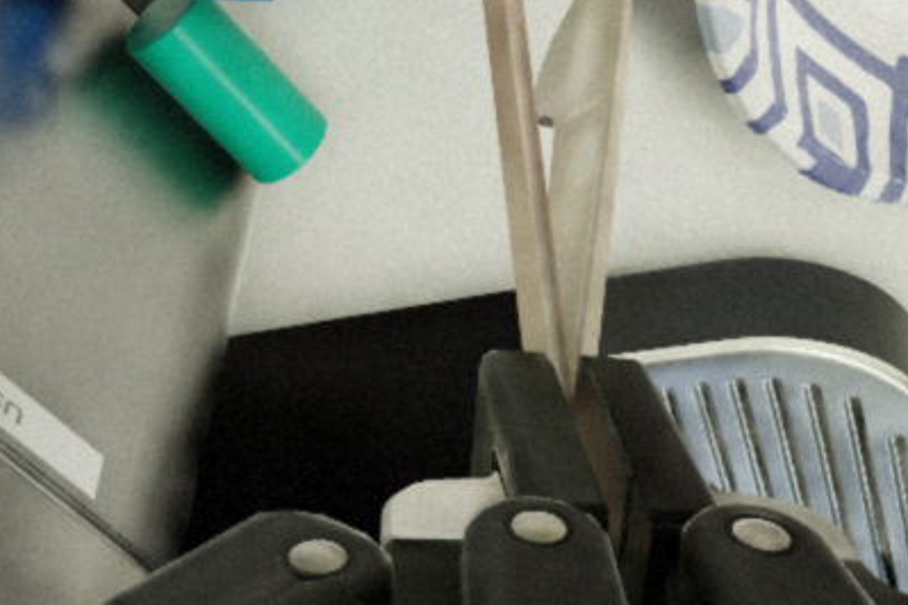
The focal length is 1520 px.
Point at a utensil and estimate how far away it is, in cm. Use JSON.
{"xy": [508, 44], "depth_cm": 19.9}
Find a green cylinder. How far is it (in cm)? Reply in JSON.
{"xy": [171, 30], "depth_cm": 42.9}
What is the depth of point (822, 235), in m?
0.485
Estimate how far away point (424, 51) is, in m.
0.457
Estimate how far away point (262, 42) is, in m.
0.462
